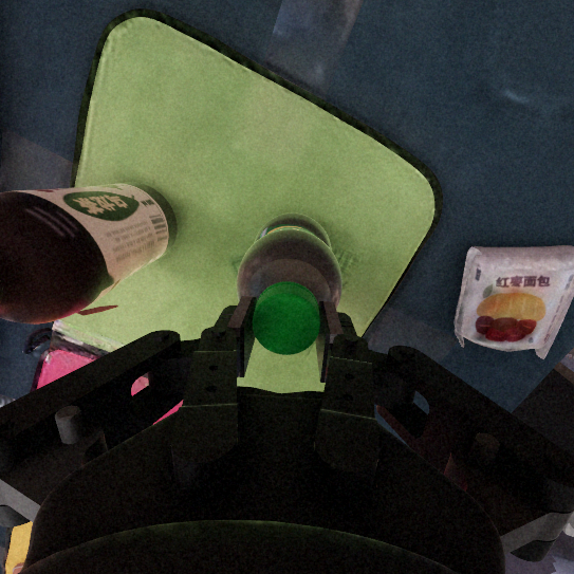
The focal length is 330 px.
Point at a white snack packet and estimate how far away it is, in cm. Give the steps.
Location: (526, 303)
Edges: (461, 288), (570, 304)
Size in pixels = sqrt((570 - 461)^2 + (304 - 288)^2) = 110 px
Real size ≈ 10.3 cm
Distance from the camera = focal length * real size / size in pixels = 330 * 10.3 / 110 = 30.9 cm
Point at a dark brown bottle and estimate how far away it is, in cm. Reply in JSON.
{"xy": [43, 254], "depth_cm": 14.9}
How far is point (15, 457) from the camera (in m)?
0.069
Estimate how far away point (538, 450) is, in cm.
7.3
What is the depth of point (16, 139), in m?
0.269
